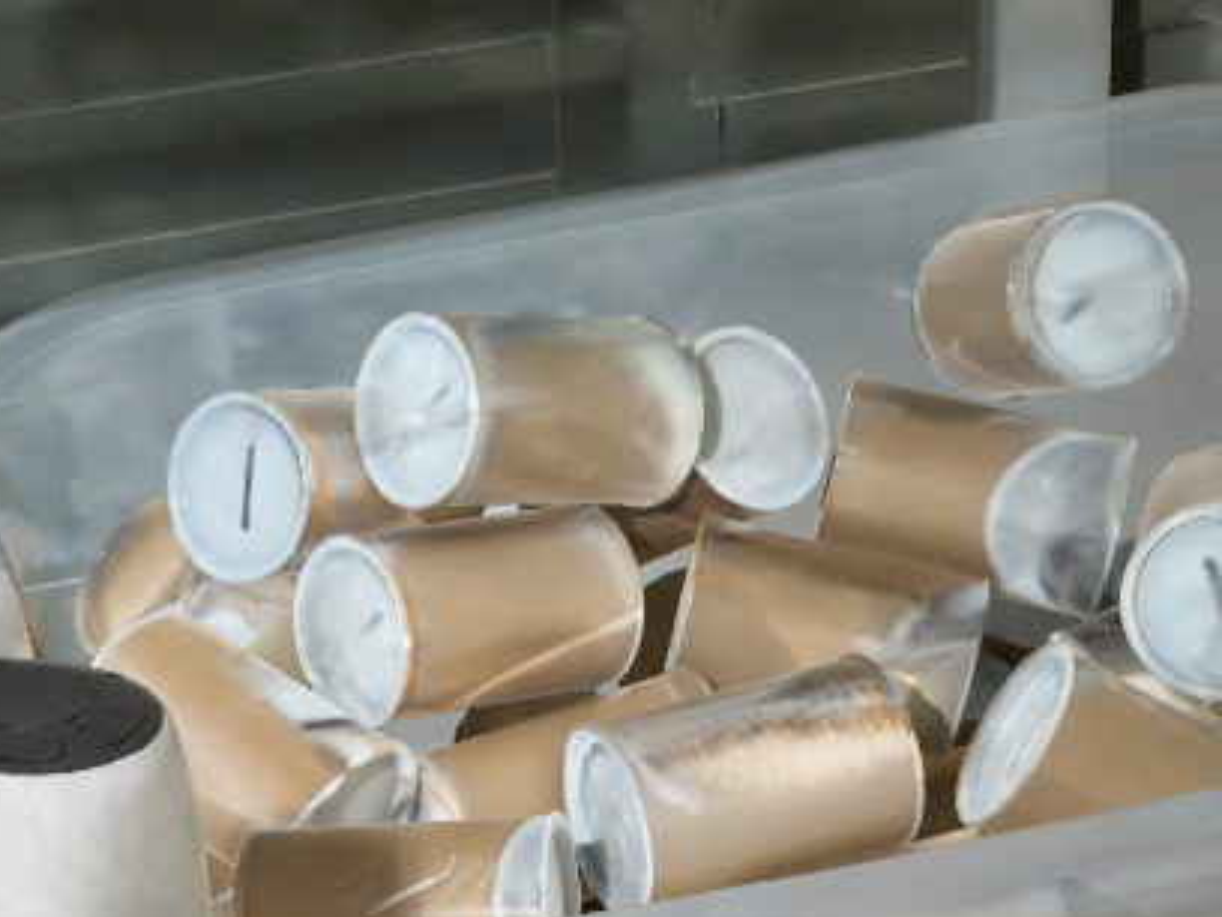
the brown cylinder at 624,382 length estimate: 0.12 m
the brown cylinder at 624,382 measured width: 0.06 m
